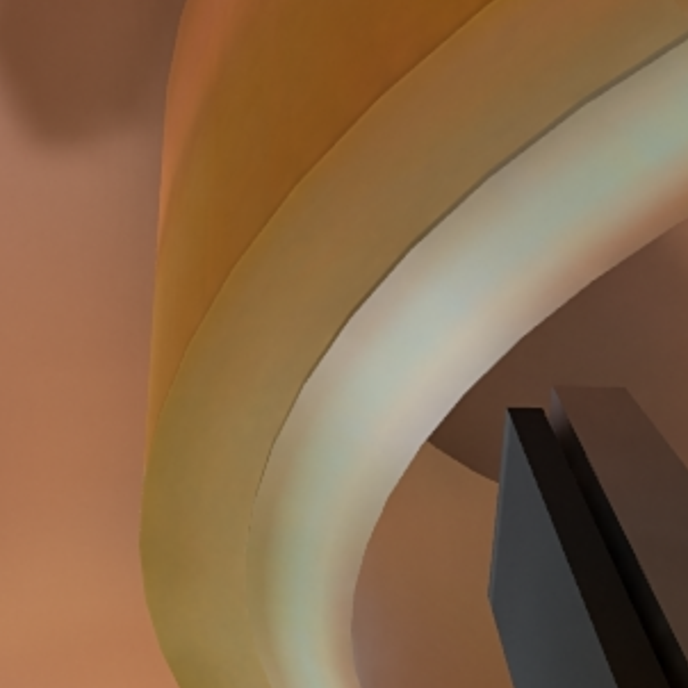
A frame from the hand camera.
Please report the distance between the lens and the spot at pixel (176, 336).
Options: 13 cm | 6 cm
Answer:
6 cm
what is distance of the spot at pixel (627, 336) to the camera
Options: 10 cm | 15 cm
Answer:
10 cm
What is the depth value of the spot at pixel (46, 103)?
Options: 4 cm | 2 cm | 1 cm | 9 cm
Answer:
9 cm
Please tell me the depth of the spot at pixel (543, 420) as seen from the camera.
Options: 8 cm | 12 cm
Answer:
8 cm
